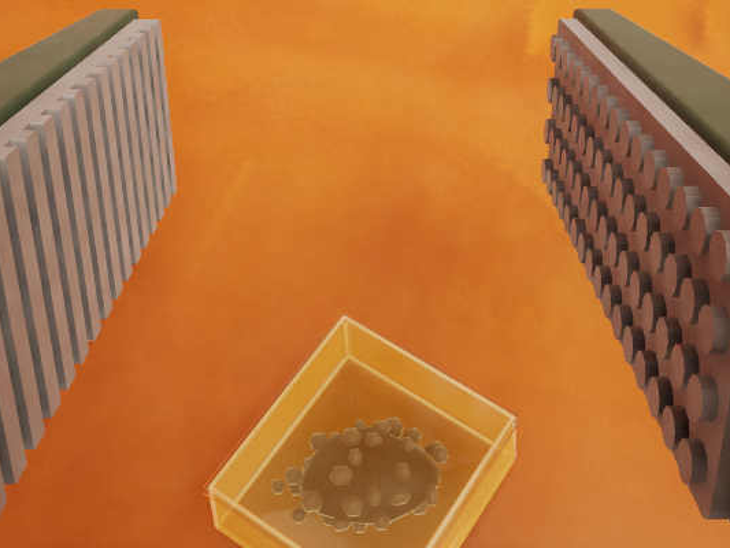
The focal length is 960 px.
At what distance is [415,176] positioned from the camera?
0.160m

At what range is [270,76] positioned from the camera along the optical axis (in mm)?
173

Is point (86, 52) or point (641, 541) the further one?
point (641, 541)

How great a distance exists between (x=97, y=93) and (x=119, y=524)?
0.066m

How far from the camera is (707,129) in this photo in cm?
7.0

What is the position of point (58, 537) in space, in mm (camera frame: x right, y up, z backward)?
(-42, -36, -131)

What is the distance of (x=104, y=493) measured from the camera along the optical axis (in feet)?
0.440

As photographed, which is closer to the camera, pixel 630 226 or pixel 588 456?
pixel 630 226

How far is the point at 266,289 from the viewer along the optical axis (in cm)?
15.0

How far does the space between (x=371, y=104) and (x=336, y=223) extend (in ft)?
0.085

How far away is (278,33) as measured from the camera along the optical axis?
17.8cm

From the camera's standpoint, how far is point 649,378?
7.5 cm

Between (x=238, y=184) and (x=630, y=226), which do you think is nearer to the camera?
(x=630, y=226)

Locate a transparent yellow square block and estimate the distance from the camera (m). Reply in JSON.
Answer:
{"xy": [421, 469], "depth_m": 0.117}

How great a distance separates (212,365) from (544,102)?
0.074 m

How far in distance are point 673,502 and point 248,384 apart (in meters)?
0.062

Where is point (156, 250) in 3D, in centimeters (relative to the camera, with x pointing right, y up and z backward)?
(-3.3, 0.4, -15.5)

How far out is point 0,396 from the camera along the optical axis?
0.066 meters
